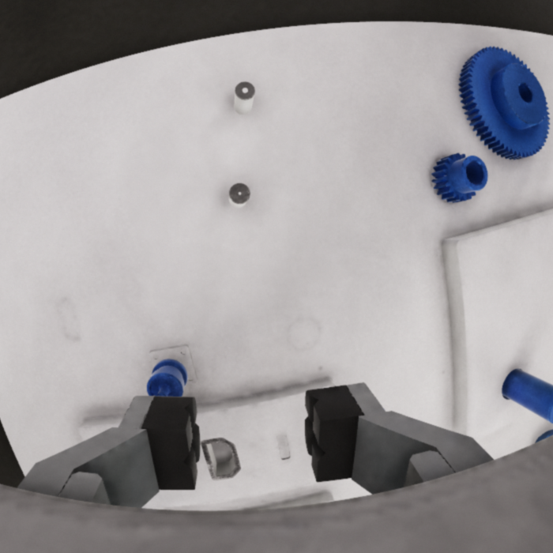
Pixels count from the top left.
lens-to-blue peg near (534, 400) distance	5.4 in
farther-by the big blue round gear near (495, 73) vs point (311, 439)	2.5 in
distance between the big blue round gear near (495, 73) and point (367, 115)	3.2 in
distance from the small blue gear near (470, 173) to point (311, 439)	5.3 in
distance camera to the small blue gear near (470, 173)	5.9 in
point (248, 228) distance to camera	5.9 in
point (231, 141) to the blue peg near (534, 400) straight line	7.2 in
